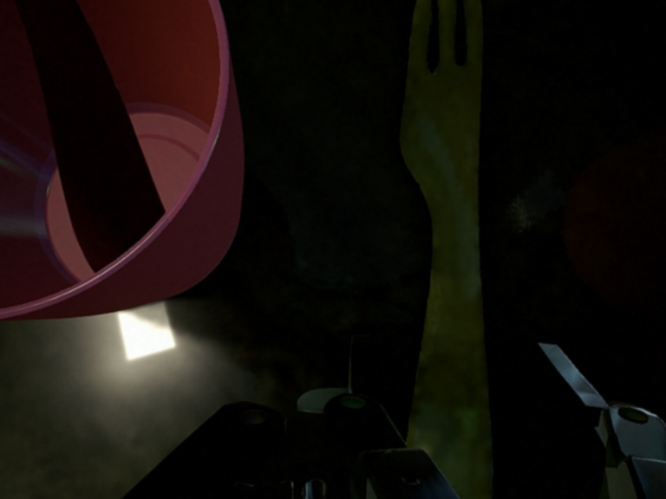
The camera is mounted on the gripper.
**Let me know the depth of the spot at pixel (75, 81).**
Approximately 12.3 cm.

**Distance of the spot at pixel (101, 402) from the lens?**
Approximately 16.8 cm.

**Need to know if the spot at pixel (625, 27) is further from the camera than the spot at pixel (85, 126).**
Yes.

**Which sits closer to the camera, the yellow-green utensil @ (456, 437) or the spot at pixel (252, 411), in this frame?**
The spot at pixel (252, 411).

